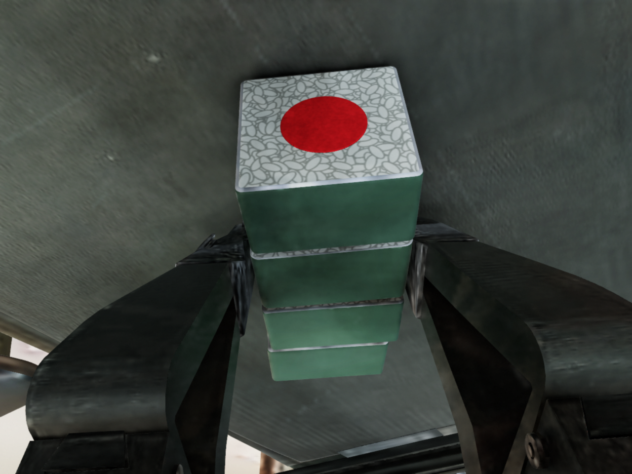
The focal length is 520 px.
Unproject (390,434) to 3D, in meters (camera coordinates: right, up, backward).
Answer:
(0.048, -0.126, -0.331)

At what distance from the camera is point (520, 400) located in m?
0.109

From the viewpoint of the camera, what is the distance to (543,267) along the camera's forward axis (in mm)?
99

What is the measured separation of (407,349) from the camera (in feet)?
0.788

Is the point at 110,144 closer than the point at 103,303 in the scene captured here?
Yes

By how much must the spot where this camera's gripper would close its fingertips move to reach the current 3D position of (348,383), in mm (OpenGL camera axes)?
(14, -78, -115)

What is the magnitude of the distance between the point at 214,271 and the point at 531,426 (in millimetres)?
67

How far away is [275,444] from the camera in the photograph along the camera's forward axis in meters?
0.331

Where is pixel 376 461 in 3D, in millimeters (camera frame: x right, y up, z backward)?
(41, -154, -355)

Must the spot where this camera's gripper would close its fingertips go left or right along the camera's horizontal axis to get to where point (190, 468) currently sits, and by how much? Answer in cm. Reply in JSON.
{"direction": "left", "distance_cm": 2.7}

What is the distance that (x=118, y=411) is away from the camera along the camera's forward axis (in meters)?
0.072

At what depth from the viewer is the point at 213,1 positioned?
0.109 meters

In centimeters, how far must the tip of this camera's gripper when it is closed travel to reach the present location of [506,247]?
7.3

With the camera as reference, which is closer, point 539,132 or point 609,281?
point 539,132

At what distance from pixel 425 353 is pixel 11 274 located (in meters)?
0.175

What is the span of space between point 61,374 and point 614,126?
0.146 m

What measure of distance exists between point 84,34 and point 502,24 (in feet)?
0.305

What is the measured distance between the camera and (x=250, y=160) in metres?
0.103

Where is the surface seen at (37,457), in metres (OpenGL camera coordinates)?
(-0.038, -0.030, -0.070)

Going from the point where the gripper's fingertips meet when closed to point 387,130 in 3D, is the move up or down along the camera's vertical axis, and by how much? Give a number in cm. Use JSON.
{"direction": "up", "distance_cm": 1.9}

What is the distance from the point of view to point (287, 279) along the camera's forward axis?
0.402 ft

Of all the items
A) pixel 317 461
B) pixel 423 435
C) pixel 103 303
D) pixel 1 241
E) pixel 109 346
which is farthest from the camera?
pixel 317 461

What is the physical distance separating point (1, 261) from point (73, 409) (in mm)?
123

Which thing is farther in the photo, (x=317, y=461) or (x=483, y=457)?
(x=317, y=461)

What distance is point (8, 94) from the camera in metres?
0.123

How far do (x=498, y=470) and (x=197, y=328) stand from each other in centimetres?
6.6

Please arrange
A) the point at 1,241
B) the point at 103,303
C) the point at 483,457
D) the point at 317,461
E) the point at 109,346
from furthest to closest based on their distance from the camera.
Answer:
the point at 317,461 → the point at 103,303 → the point at 1,241 → the point at 483,457 → the point at 109,346
